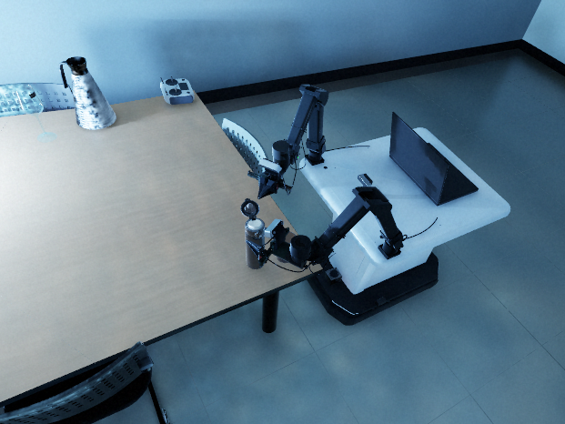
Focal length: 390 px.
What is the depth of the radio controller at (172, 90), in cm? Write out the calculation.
True size: about 14.4 cm
Opposite edges: (162, 91), (191, 89)
Apparent size = sqrt((191 - 162)^2 + (91 - 89)^2) = 29 px
Distance = focal length * true size / apparent size = 390 * 14.4 / 29 = 193.7 cm
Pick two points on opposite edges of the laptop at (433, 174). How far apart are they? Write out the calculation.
True size: about 43.3 cm
Opposite edges: (390, 134), (459, 198)
Apparent size = sqrt((459 - 390)^2 + (198 - 134)^2) = 94 px
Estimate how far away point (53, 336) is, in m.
1.174
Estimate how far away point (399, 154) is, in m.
1.841
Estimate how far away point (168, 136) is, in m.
1.819
